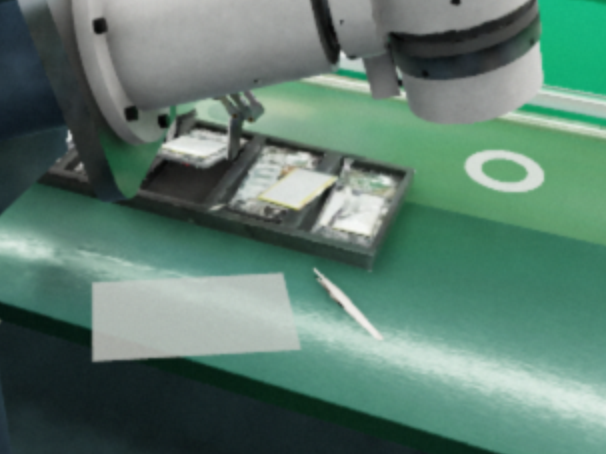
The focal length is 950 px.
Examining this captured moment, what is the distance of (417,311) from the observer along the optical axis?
1.013 metres

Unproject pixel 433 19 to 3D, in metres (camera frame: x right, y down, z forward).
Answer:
(0.063, -0.103, 0.484)

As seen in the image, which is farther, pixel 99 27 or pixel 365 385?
pixel 365 385

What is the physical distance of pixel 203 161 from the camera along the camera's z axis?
43.51 inches

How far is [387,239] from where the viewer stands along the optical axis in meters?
1.111

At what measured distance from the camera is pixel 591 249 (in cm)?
112.4

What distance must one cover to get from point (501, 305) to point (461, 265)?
7.2cm

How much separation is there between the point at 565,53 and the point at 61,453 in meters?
1.104

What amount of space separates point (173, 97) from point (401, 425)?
465 mm

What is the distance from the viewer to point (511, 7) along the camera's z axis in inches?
19.05

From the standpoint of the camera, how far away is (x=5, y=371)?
6.180 ft

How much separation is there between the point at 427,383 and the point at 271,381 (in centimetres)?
14.9

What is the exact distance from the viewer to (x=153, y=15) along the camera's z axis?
50.2 centimetres

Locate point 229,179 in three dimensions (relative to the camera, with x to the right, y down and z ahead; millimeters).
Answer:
(-89, -58, 1147)

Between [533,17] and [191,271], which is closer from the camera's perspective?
[533,17]

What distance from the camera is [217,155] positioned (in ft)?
3.743

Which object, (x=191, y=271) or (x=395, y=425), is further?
(x=191, y=271)
